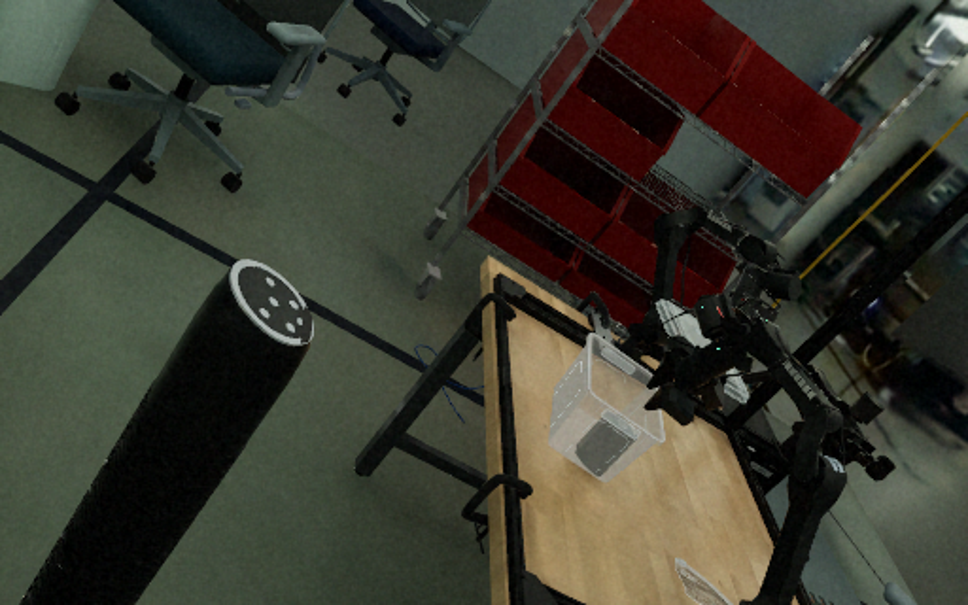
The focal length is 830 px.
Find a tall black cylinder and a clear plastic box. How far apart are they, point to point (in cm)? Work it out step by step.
Tall black cylinder: at (110, 530), depth ~ 111.5 cm
Clear plastic box: at (579, 430), depth ~ 152.9 cm
Gap in the image plane ~ 68.4 cm
Depth gap = 152.9 - 111.5 = 41.4 cm
Distance = sqrt(gap in the image plane**2 + depth gap**2) = sqrt(68.4**2 + 41.4**2) = 80.0 cm
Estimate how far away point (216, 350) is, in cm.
97.9
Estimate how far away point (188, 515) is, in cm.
112.7
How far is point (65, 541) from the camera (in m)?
1.17
